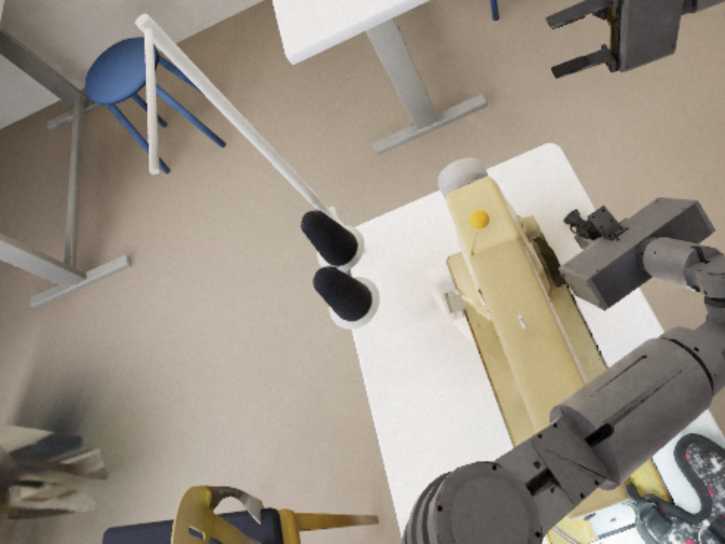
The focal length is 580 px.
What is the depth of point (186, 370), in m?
1.946
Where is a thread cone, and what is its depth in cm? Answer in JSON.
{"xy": [348, 292], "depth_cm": 83.9}
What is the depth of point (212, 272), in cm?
211.3
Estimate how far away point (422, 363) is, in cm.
97.3
